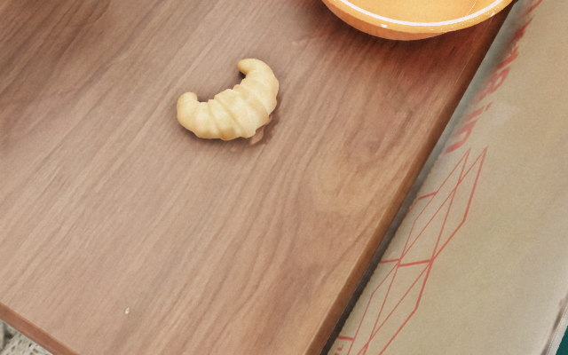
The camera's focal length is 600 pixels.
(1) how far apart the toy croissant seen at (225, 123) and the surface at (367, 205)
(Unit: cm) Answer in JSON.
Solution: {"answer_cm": 9.7}
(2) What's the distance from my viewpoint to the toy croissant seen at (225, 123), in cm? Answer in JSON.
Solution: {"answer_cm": 34.8}
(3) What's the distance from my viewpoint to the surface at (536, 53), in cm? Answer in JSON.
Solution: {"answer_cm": 35.4}
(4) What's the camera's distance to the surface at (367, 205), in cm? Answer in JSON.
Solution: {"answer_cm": 35.7}
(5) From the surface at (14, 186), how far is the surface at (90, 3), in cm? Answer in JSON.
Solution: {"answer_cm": 13.2}
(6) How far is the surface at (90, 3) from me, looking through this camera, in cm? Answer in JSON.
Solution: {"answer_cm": 39.4}
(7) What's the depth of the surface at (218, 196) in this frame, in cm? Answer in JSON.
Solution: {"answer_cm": 35.4}
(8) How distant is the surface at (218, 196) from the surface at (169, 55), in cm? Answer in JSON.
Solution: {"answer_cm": 10.1}
